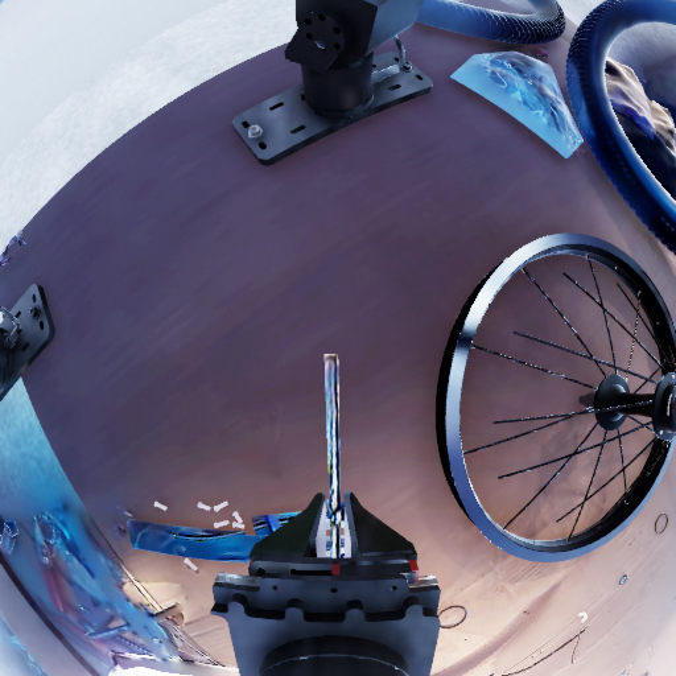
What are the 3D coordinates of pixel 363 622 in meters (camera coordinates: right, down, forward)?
(0.009, 0.095, 0.084)

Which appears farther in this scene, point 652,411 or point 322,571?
point 652,411

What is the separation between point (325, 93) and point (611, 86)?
1.453 feet

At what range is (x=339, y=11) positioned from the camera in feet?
0.456

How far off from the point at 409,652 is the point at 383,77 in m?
0.405

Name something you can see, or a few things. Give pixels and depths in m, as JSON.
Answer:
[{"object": "plastic bag", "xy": [527, 98], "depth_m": 0.260}, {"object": "dark bicycle tire", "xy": [582, 52], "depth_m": 0.218}, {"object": "thin metal bar", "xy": [332, 423], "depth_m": 0.182}, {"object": "dark blue tire", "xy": [498, 27], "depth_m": 0.259}]

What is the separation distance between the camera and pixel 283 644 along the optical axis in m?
0.082

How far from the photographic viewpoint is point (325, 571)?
0.340 ft

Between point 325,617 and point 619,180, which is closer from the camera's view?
point 325,617

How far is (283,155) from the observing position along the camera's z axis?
262mm

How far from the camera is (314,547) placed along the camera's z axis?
123mm

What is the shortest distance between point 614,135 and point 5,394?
0.741m

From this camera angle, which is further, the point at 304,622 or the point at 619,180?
the point at 619,180

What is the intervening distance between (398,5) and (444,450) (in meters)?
0.317

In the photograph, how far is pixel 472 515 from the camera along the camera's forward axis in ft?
0.698

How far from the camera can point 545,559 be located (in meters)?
0.207

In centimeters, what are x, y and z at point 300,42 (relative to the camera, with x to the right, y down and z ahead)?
(-2.7, -21.0, 17.4)

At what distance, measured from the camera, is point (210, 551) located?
8.92 inches
